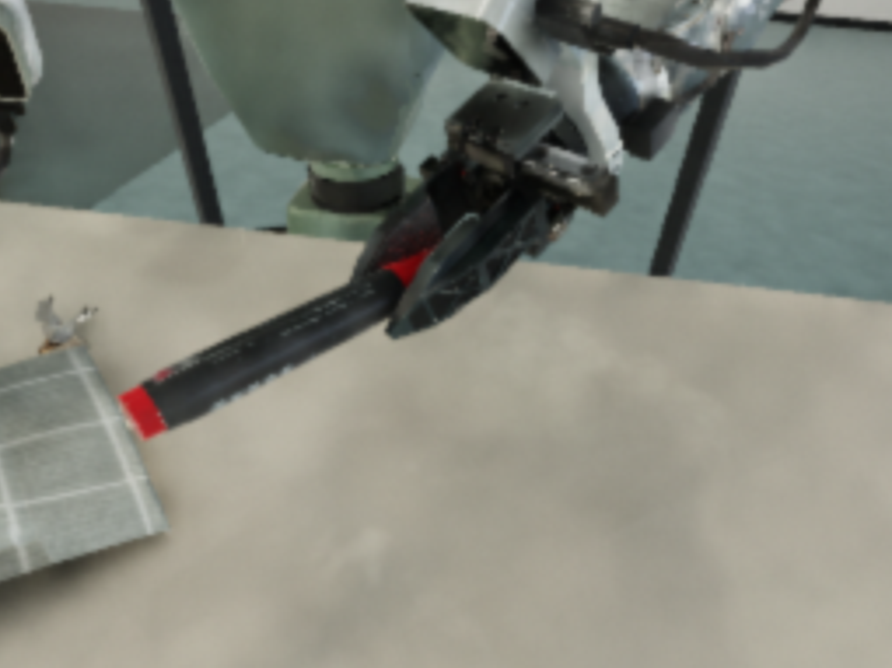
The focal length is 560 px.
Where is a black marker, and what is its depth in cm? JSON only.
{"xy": [250, 358], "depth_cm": 17.2}
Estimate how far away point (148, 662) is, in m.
0.189
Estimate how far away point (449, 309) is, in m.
0.211
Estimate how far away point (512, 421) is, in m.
0.284
